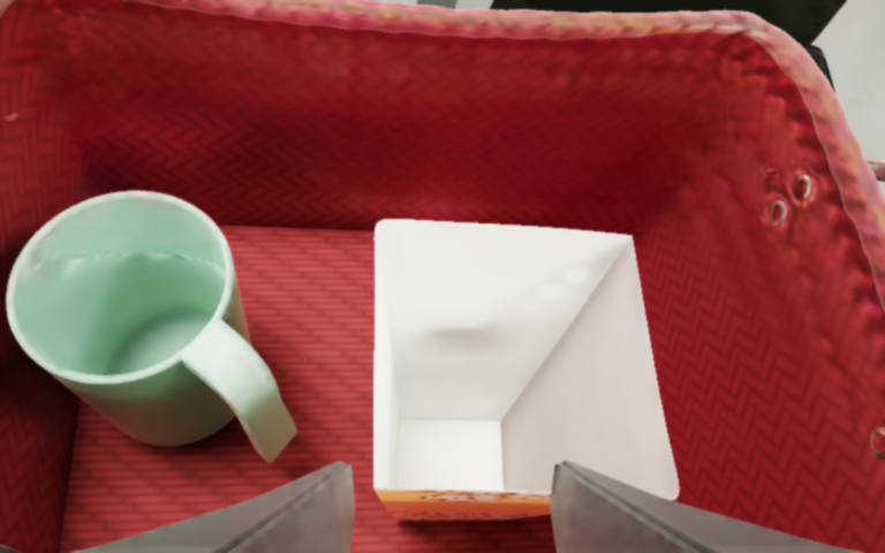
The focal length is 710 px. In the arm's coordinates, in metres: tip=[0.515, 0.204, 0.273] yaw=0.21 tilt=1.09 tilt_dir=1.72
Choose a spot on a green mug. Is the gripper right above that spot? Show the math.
Green mug: at (153, 262)
Going straight down, the gripper lands: below the image
Gap right in the image: about -0.122 m
Gap up in the image: about 0.144 m
Image right, in the arm's axes = (cos(yaw), sin(yaw)) = (cos(0.21), sin(0.21)) = (0.978, 0.208)
Image up, in the arm's axes = (-sin(yaw), cos(yaw)) = (-0.208, 0.978)
Move = gap right * image right + gap up * image up = -0.122 * (0.978, 0.208) + 0.144 * (-0.208, 0.978) = (-0.149, 0.115) m
New position = tip + move = (0.515, 0.204) + (-0.149, 0.115) = (0.366, 0.319) m
Distance to move = sqrt((-0.149)^2 + 0.115^2) = 0.188 m
Lined up (within 0.02 m)? 0.188 >= 0.02, so no
